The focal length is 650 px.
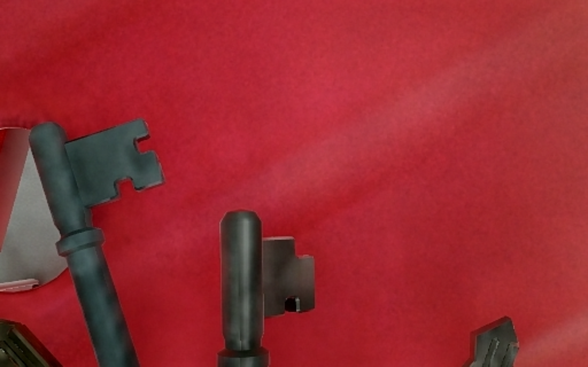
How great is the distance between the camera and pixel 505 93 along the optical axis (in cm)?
12.1

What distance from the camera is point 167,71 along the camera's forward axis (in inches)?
4.90

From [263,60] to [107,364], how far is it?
2.60 inches

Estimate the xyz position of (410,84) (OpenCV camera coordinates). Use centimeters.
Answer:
(2.2, -1.9, 12.2)

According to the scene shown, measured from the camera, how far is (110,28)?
0.12m

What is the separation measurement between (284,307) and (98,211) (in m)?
0.06

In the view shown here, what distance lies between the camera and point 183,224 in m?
0.12

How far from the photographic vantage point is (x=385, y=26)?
0.401 feet

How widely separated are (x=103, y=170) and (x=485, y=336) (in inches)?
1.98

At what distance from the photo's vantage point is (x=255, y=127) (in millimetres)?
123

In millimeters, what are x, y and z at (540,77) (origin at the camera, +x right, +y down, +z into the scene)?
(46, -20, 121)

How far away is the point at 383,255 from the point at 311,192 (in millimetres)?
18

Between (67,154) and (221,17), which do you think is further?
(221,17)

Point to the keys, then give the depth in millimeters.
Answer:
(64,165), 82 millimeters

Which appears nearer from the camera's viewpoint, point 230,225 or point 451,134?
point 230,225

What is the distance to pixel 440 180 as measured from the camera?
0.398 ft

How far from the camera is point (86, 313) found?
0.08 meters
